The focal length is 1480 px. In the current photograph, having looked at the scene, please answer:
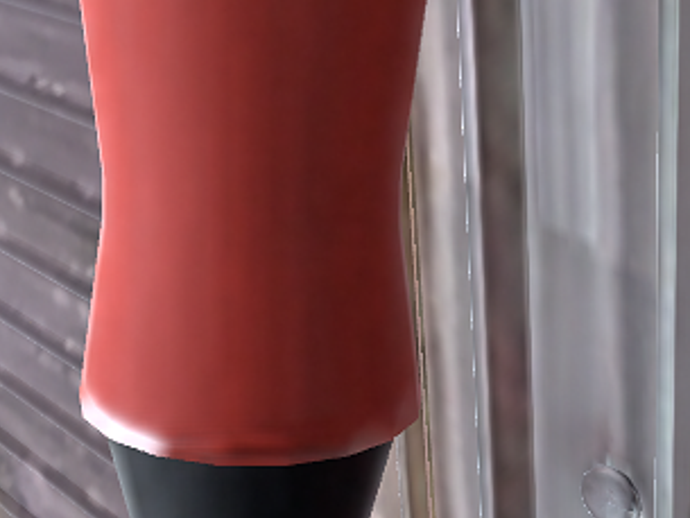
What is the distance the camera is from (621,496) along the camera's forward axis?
19.0 centimetres

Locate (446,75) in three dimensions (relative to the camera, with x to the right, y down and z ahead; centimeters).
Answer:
(1.3, -2.4, 19.1)

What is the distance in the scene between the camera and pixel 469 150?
180 millimetres

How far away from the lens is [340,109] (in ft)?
0.28

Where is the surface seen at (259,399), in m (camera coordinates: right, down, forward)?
(-0.005, 0.008, 0.088)

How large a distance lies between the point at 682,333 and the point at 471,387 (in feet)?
0.17

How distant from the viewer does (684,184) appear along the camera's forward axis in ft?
0.51

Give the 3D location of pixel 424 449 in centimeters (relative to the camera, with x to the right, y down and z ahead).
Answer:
(1.2, 2.8, 22.0)

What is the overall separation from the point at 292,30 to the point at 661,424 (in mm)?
99

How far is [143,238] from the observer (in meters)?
0.09

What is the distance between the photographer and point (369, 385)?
91 millimetres

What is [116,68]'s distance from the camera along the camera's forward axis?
0.09 metres

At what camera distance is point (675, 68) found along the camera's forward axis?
150 mm

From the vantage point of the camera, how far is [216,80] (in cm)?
8.3

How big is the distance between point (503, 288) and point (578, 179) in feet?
0.06

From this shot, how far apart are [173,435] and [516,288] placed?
0.356ft
